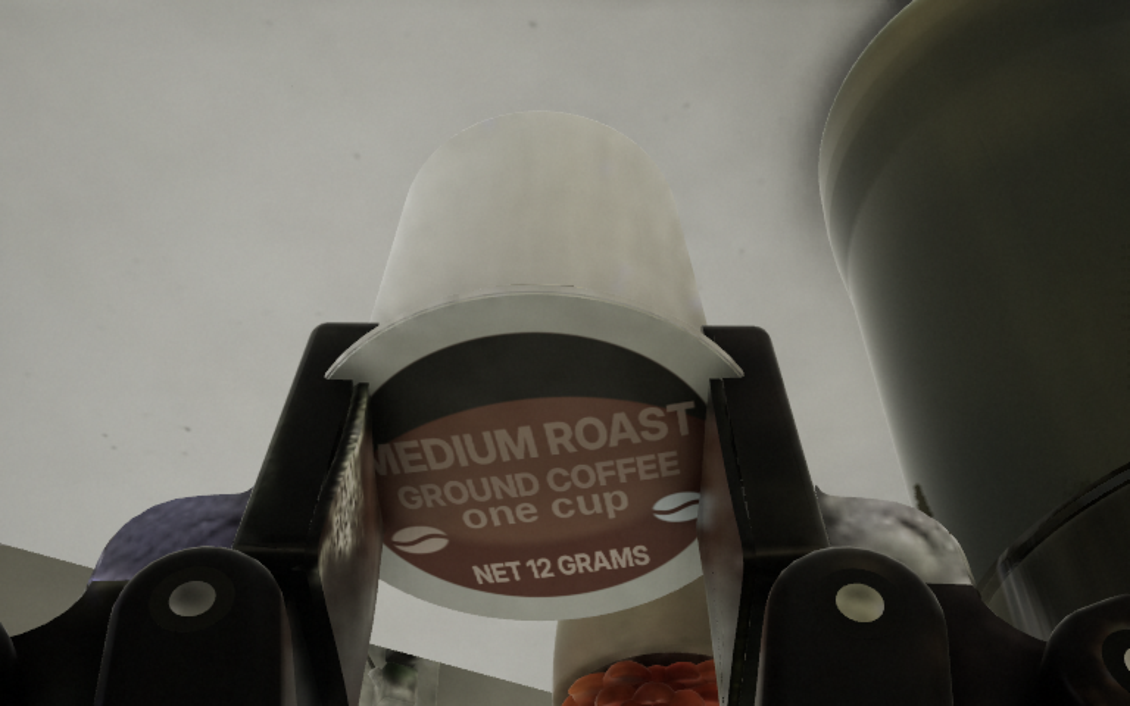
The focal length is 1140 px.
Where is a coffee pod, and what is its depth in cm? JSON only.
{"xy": [565, 312], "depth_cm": 10.5}
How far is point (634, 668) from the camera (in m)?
0.29
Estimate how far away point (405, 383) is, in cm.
11.0
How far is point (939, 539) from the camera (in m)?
0.10
